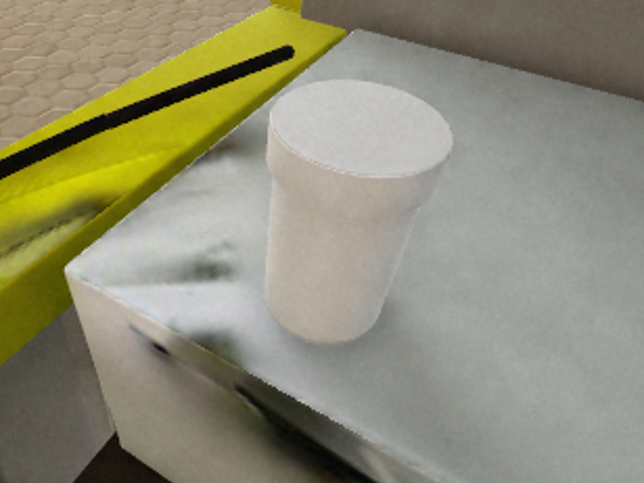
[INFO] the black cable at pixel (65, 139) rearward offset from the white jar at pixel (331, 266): 7cm
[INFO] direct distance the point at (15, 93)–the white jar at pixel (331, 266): 229cm
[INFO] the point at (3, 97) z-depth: 188cm
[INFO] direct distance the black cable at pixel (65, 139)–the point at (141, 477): 19cm
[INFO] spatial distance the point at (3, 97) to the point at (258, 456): 224cm
